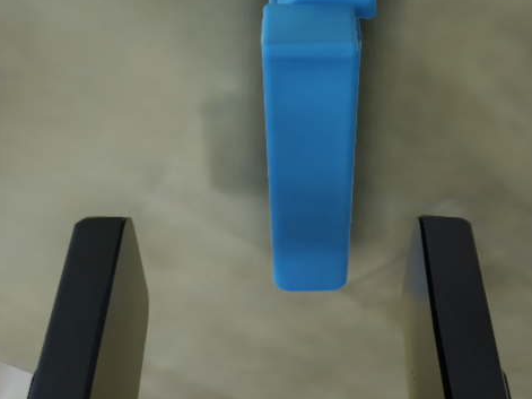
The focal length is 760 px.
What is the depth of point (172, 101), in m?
0.109
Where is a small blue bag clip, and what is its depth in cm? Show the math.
Pixel: (308, 155)
Edge pixels: (265, 119), (355, 125)
Span in pixels = √((355 - 265)² + (125 - 119)²) = 90 px
Real span ≈ 1.2 cm
Distance from the camera = focal length · real span / span in pixels = 760 · 1.2 / 90 = 10.1 cm
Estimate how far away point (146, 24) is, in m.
0.100
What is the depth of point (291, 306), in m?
0.147
